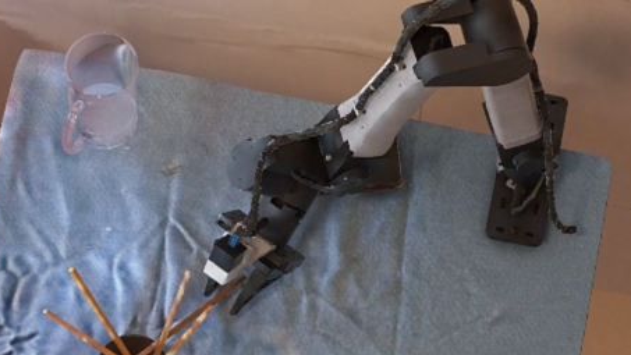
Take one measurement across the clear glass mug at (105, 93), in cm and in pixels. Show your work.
Actual size ≈ 7.9 cm
Edge pixels: (68, 93), (136, 93)
Size in the image = 136 − 68 = 68 px
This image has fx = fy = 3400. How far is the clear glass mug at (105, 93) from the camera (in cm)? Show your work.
Distance from the camera = focal length × actual size / size in the image = 3400 × 7.9 / 68 = 395.0 cm
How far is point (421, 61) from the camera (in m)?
3.696
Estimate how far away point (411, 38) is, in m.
3.722
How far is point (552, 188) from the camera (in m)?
3.941
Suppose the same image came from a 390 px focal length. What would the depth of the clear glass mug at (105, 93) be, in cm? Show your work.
Distance from the camera = focal length × actual size / size in the image = 390 × 7.9 / 68 = 45.3 cm
